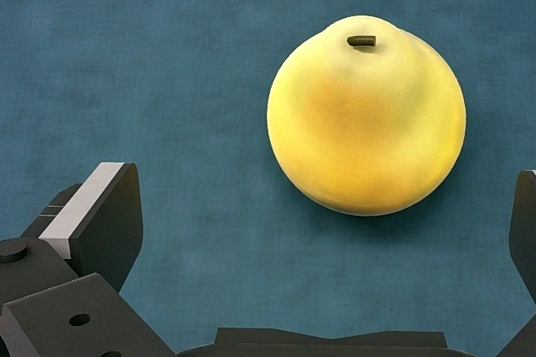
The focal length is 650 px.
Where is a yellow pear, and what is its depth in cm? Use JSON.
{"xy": [373, 113], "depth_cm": 21.2}
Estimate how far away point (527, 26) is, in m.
0.31
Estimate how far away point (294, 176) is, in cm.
24.3
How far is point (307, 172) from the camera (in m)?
0.23
